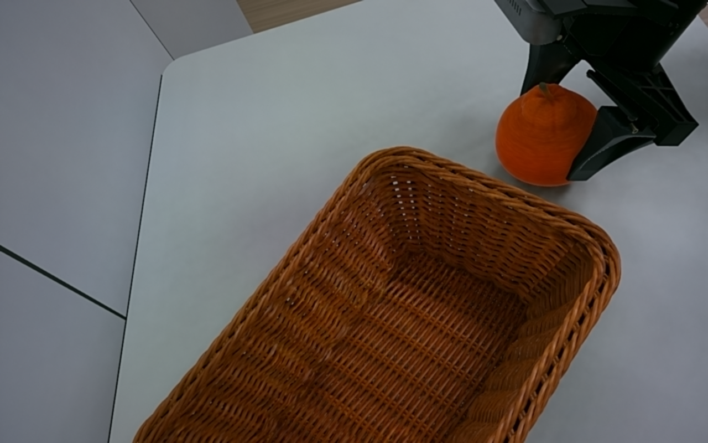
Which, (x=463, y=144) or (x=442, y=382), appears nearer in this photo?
(x=442, y=382)

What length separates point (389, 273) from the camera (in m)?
0.431

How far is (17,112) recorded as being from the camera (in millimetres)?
429

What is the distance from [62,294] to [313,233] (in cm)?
22.5

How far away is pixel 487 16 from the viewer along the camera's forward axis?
58.2 cm

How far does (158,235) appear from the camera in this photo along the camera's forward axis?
21.35 inches

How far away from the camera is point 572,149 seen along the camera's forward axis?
0.396 m

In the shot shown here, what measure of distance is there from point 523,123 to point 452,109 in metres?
0.129

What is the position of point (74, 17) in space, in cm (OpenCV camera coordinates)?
(-29.0, -21.1, 53.6)

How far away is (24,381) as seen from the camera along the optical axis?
1.228ft

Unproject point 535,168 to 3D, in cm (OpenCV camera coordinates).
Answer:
(14.4, -4.3, 41.1)

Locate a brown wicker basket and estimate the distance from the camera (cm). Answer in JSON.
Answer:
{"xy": [574, 266], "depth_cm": 33.7}

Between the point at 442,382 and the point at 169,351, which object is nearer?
the point at 442,382

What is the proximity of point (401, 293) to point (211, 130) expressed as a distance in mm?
321

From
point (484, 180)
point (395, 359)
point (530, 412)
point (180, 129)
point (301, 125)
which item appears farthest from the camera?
point (180, 129)

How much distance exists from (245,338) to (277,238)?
0.158m

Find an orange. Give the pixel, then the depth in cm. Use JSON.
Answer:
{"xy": [535, 138], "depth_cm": 40.1}

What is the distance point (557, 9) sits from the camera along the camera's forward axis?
307 mm

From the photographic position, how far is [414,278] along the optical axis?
0.424 meters
